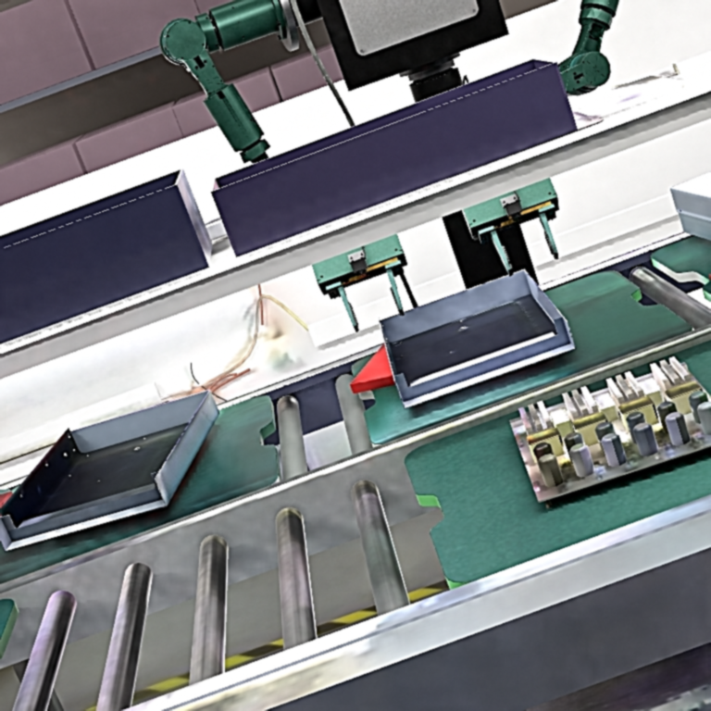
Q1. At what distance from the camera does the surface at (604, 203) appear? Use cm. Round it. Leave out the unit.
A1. 377

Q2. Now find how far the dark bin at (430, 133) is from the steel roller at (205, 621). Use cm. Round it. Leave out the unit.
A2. 65

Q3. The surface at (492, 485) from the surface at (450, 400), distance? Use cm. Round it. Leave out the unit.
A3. 36

